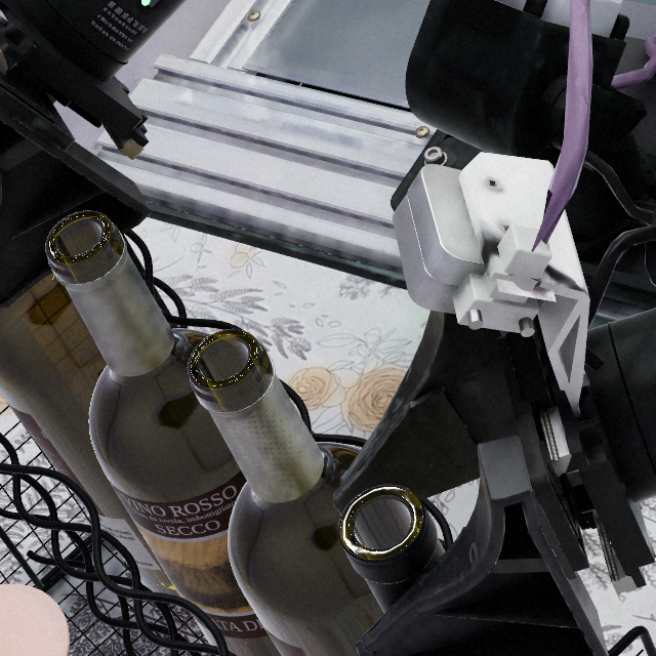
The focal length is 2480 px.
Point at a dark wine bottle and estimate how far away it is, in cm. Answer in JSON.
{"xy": [390, 517], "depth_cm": 81.5}
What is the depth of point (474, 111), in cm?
110.5
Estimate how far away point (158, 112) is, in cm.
140.7
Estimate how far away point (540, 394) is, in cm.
74.8
